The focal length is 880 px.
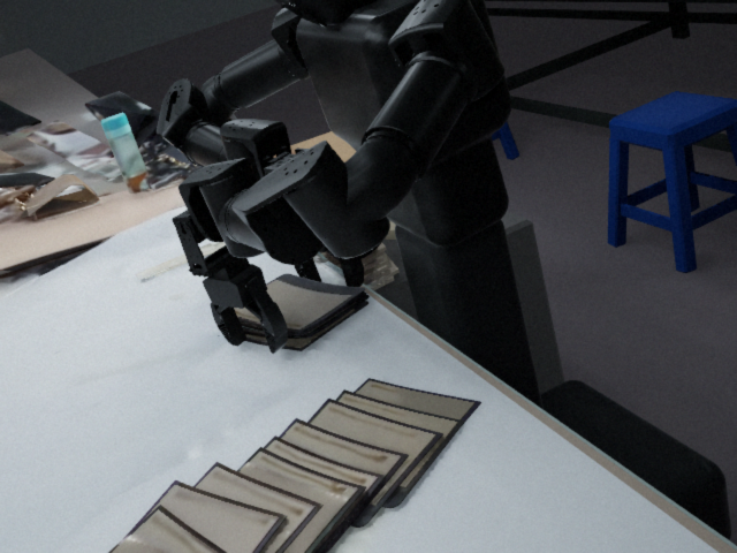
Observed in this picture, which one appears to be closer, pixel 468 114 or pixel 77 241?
pixel 468 114

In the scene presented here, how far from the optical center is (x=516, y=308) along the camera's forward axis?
1.485 m

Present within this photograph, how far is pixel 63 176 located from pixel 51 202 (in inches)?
3.17

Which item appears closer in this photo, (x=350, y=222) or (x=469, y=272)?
(x=350, y=222)

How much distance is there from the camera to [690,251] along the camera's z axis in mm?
2749

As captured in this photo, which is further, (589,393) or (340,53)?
(589,393)

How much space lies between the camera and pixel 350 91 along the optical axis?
131.0 centimetres

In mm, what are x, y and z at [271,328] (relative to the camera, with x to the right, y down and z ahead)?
(-145, 78, 1302)

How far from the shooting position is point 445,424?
106.5cm

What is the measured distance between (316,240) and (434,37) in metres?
0.290

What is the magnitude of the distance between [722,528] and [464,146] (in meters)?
0.915

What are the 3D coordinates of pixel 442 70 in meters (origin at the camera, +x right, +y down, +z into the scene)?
(0.090, -0.248, 1.058)

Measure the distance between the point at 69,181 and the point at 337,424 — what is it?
155.9 centimetres

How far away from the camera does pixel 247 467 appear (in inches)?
41.88

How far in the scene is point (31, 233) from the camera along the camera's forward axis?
7.416 feet

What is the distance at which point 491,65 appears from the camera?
1126 mm

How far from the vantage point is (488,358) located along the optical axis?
1.489 m
